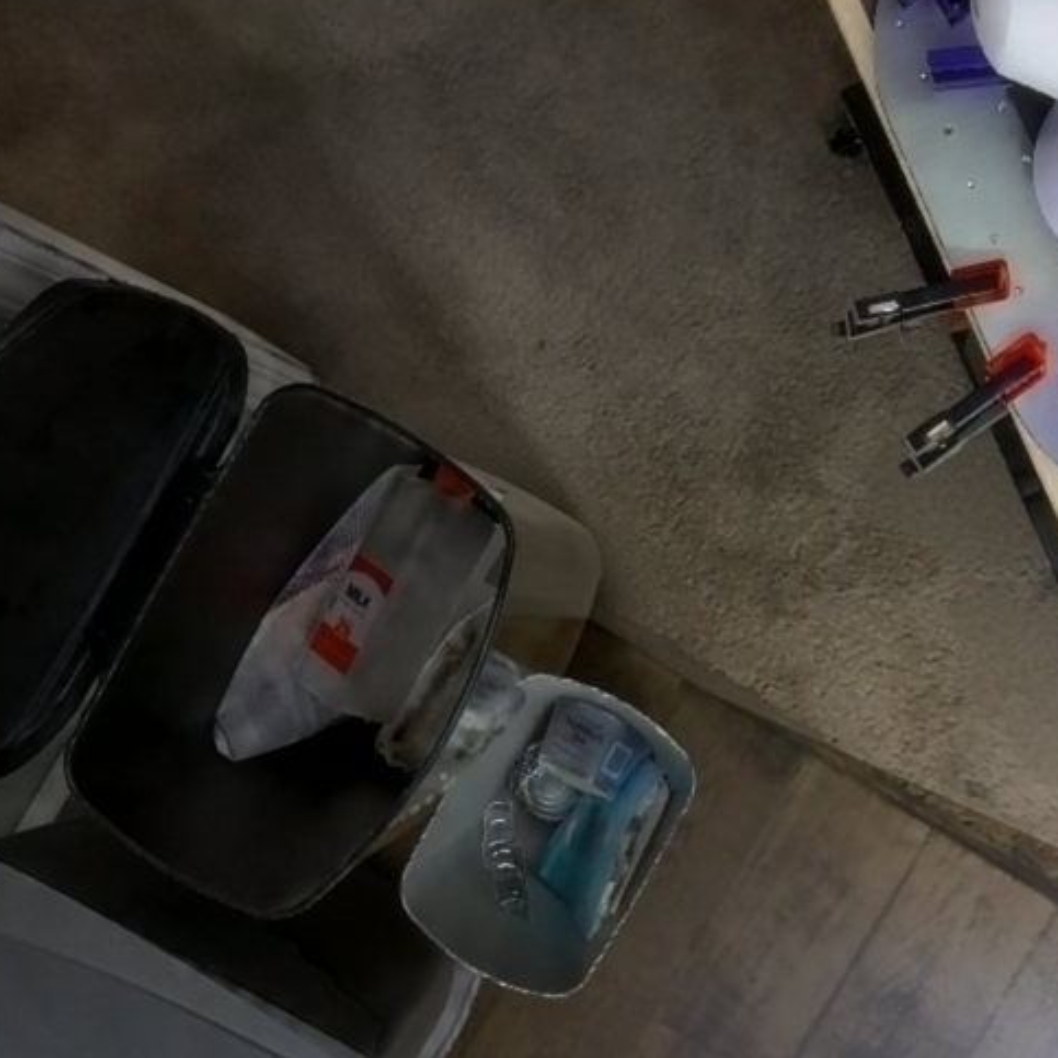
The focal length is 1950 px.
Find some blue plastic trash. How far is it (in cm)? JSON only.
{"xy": [592, 881], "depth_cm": 196.8}
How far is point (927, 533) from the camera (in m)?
2.065
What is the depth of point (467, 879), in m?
1.947
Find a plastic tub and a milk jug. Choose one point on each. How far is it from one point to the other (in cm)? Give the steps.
Plastic tub: at (588, 761), depth: about 194.9 cm
Milk jug: at (395, 566), depth: about 180.7 cm
Difference in the image plane: about 25.9 cm
Depth difference = 194.9 - 180.7 = 14.2 cm
Straight-line distance = sqrt(difference in the image plane^2 + depth difference^2) = sqrt(25.9^2 + 14.2^2) = 29.5 cm
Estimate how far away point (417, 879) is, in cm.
182.5
